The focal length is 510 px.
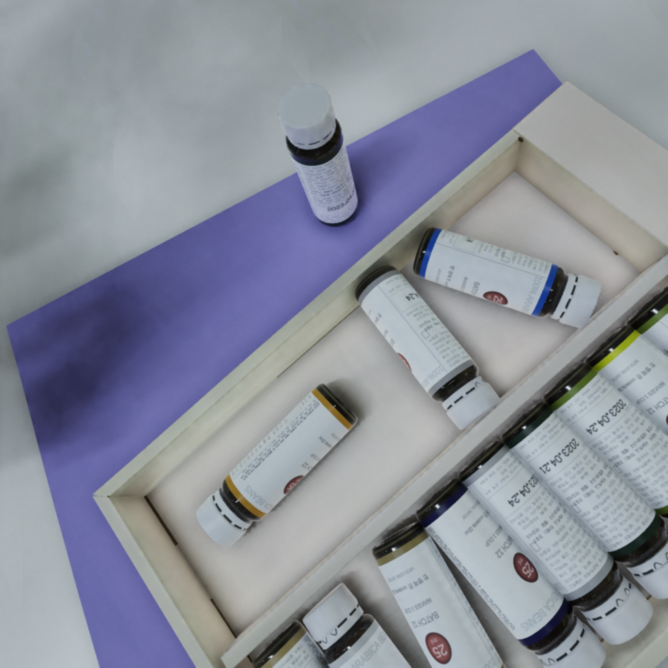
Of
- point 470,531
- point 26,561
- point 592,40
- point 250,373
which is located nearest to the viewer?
point 470,531

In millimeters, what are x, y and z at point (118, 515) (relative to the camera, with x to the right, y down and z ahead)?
(-91, 77, 213)

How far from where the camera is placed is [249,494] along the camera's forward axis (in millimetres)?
209

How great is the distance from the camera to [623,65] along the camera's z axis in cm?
26.6

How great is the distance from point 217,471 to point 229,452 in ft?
0.034

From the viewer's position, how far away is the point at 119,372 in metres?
0.263

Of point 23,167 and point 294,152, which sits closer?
point 294,152

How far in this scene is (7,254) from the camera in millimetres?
299

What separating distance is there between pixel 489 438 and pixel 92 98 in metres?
0.313

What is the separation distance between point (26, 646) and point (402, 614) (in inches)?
6.88

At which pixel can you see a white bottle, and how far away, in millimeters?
(437,636), 184 millimeters

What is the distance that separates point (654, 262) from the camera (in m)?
0.218

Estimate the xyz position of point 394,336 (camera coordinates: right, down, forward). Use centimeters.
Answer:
(2.7, 0.1, 22.1)

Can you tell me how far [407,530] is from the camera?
0.648 ft

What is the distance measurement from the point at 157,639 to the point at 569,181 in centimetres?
27.5

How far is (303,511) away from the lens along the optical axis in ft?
0.745

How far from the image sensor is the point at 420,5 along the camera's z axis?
0.982 feet
